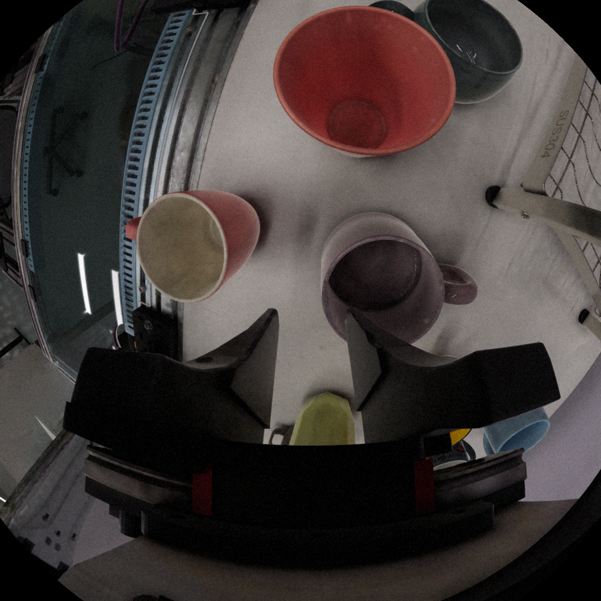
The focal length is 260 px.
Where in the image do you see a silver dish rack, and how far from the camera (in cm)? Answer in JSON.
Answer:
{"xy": [525, 204], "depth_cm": 14.0}

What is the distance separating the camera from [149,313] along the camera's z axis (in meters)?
0.32

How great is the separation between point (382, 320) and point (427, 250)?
0.10m

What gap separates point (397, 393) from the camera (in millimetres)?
71

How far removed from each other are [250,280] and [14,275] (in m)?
0.81

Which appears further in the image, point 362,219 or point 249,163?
point 249,163

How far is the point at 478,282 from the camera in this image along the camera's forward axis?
236mm

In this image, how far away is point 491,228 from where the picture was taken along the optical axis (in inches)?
8.23

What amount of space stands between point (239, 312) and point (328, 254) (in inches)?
6.09

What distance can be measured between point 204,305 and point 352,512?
0.31 m

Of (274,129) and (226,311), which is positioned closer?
(274,129)

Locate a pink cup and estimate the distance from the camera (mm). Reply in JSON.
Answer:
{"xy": [198, 261], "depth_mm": 233}

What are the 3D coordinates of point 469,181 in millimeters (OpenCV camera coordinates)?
(167, -118, 195)

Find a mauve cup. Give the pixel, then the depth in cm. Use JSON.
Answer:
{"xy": [373, 247], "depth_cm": 23.5}

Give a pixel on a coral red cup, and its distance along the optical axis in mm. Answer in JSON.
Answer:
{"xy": [349, 77], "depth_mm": 138}

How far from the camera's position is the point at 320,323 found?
29.0cm

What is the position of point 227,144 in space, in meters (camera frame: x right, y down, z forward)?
(-0.074, -0.158, 0.220)

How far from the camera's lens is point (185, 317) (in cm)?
32.1

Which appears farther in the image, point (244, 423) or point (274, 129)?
point (274, 129)

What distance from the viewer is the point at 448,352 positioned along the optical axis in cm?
28.0

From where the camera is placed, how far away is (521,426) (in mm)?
209
